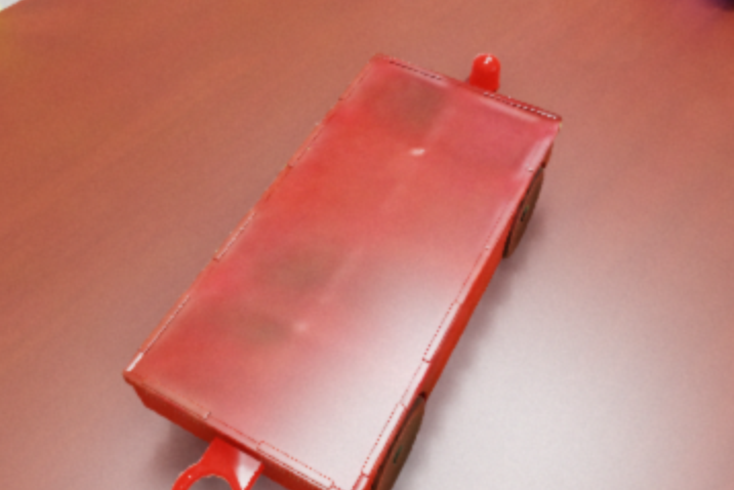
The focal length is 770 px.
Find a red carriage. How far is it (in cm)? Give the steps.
Location: (454, 181)
Endpoints: (244, 215), (442, 372)
Span in pixels = √((442 - 244)² + (372 - 215)²) = 253 px
Real span ≈ 7.8 cm
Depth = focal length × real span / span in pixels = 770 × 7.8 / 253 = 23.7 cm
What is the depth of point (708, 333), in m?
0.263
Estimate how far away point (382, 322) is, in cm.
21.9
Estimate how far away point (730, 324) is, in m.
0.265
